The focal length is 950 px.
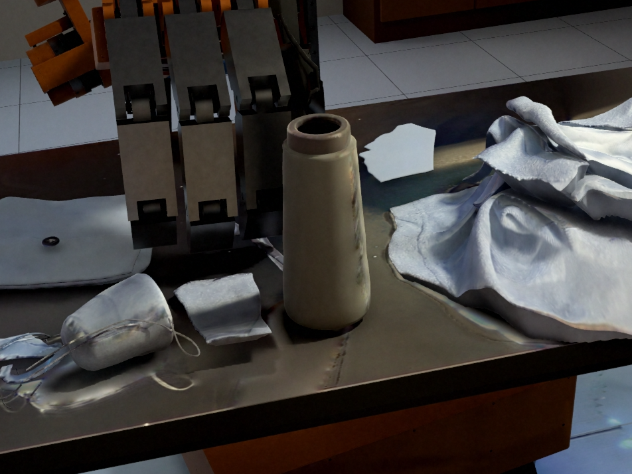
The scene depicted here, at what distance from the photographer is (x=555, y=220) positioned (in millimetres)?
578

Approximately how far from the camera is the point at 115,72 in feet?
1.87

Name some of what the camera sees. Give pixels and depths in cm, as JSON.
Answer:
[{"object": "fabric scrap", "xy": [232, 306], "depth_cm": 58.9}, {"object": "thread cone", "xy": [327, 247], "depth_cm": 53.6}]

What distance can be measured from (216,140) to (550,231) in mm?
210

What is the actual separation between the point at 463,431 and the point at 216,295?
896mm

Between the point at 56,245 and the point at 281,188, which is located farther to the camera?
the point at 56,245

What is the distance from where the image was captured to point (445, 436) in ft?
4.59

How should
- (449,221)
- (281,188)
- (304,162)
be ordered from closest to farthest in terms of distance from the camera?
(304,162) → (281,188) → (449,221)

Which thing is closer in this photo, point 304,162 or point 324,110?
point 304,162

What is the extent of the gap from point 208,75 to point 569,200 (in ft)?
0.77

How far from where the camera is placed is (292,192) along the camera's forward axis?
0.53 metres

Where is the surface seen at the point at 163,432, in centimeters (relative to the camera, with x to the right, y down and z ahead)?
(-8.2, 10.5, 51.0)

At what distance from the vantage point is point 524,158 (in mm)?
604

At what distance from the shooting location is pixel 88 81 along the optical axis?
1.15 meters

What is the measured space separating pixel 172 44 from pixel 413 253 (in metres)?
0.21

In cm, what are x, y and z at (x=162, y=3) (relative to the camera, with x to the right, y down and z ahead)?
(-9.6, -14.7, 59.5)

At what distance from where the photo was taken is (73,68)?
3.657 feet

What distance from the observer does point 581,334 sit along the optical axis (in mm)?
545
